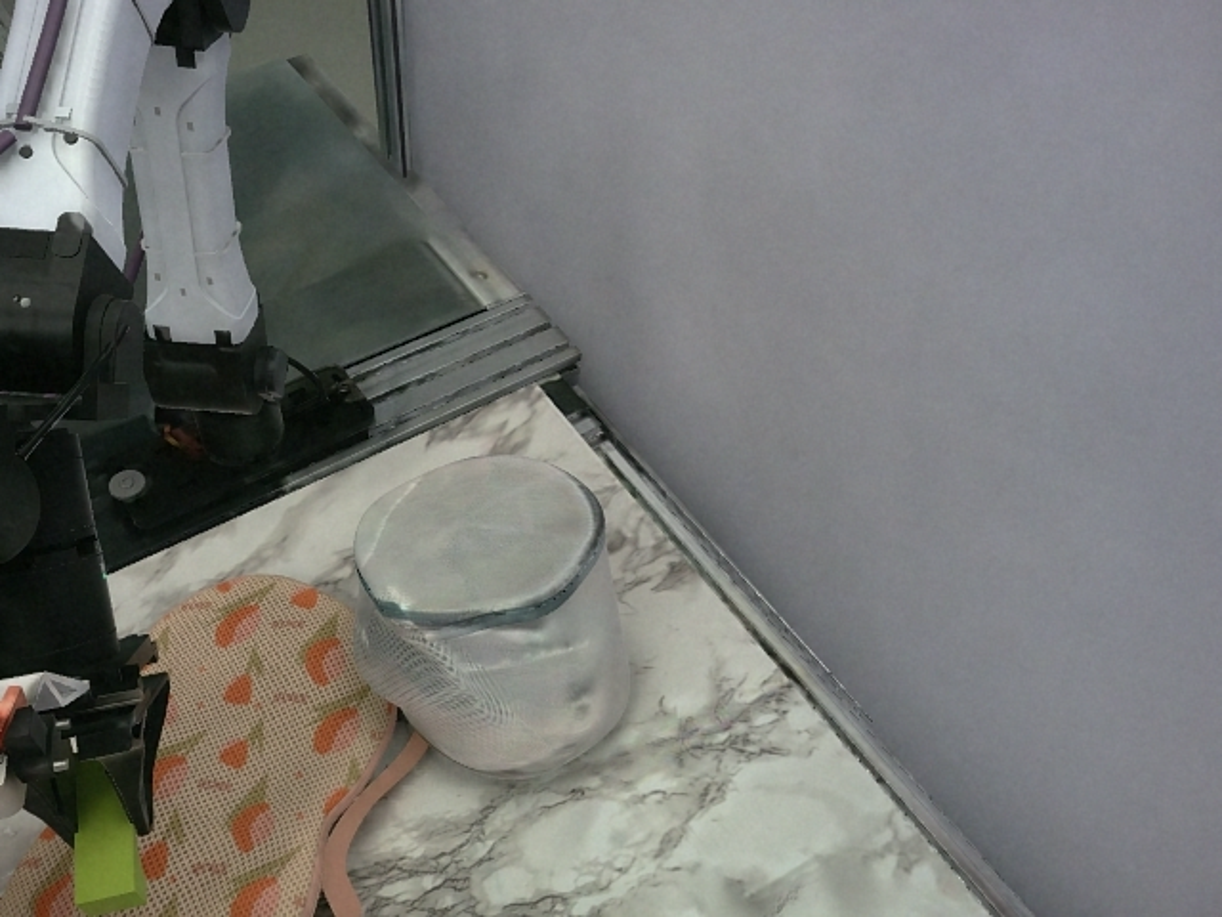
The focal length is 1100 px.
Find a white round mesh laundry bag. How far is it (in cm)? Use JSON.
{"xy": [470, 616], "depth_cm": 63.9}
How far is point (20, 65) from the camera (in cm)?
49.8
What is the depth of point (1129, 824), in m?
0.646
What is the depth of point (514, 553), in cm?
67.9
